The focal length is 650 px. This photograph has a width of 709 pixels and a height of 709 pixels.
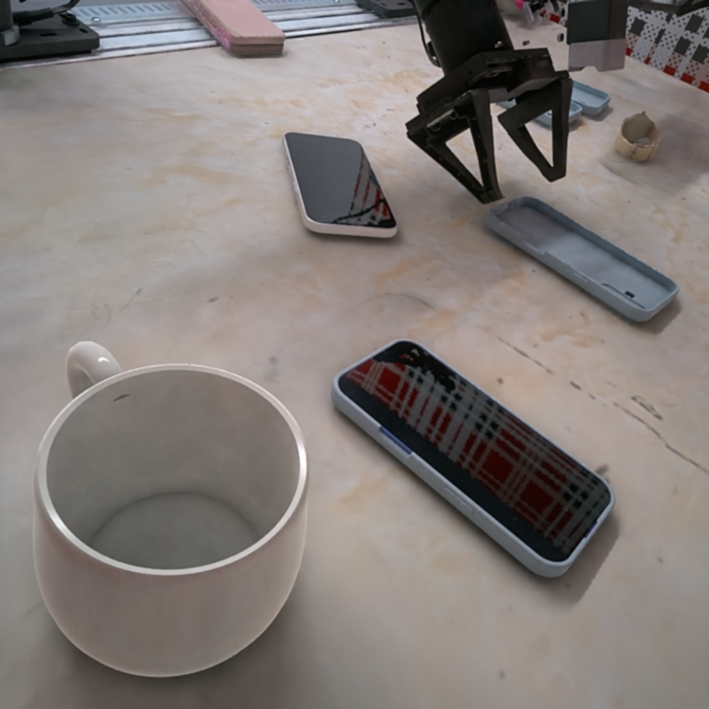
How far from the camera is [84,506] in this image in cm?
26.7

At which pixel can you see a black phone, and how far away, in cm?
[533, 504], 32.0 cm

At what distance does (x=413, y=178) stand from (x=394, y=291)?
169 mm

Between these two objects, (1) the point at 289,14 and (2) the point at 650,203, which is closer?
(2) the point at 650,203

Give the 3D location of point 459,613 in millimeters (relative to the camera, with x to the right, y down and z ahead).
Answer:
(45, 112, 284)

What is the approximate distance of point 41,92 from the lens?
542mm

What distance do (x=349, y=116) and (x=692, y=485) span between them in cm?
44.8

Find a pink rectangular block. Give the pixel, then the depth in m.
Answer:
[235, 19], 0.698 m

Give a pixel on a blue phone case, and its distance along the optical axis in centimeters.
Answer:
[593,258], 52.7 centimeters

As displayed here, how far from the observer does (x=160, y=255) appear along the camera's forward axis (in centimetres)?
41.9

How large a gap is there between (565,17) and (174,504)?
113.8 centimetres

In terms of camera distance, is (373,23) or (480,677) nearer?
(480,677)

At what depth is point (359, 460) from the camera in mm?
333

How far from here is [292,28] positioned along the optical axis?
2.572 ft

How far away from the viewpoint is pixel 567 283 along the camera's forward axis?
497mm

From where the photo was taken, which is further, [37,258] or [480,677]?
[37,258]

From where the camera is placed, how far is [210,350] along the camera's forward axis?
0.367 metres

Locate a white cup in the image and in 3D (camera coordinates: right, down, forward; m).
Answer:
(130, 567), at (-0.064, 0.061, 0.187)

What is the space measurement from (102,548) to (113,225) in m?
0.240

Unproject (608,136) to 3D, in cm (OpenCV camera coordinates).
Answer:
(28.9, -24.8, 74.4)

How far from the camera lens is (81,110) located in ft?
1.752

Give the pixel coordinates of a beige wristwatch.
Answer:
(639, 129)
